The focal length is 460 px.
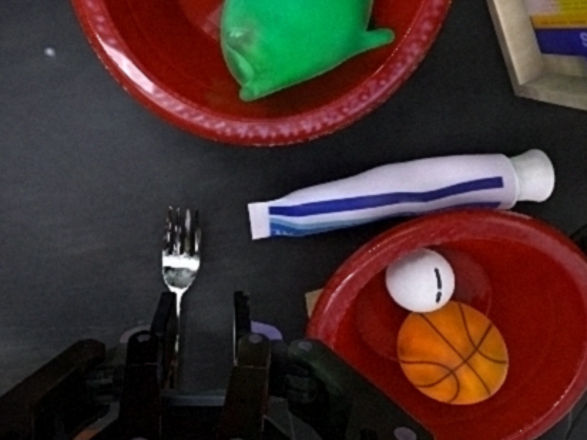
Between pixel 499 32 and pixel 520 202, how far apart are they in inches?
4.32

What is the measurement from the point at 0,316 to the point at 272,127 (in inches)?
9.34

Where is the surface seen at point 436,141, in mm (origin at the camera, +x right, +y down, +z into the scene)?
(86, -49, 299)

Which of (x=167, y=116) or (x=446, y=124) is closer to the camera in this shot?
(x=167, y=116)

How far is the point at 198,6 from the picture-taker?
0.24 m

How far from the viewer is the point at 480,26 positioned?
27.7 centimetres

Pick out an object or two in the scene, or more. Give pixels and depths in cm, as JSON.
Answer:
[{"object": "orange ball", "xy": [458, 370], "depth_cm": 28.6}, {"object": "white ball", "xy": [422, 271], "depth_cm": 28.9}, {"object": "silver fork", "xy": [178, 276], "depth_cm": 30.2}]

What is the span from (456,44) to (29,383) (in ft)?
0.90

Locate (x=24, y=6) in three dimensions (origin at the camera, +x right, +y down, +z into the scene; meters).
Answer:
(-0.151, -0.120, 0.235)

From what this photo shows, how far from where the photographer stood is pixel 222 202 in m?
0.29

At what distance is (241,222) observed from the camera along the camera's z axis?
300 mm

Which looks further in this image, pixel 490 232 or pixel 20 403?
pixel 490 232

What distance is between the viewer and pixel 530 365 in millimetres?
329

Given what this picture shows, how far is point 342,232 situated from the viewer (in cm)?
31.3

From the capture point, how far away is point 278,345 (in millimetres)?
183

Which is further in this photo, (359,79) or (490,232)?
(490,232)

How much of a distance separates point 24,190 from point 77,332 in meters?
0.11

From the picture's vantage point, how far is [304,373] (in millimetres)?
171
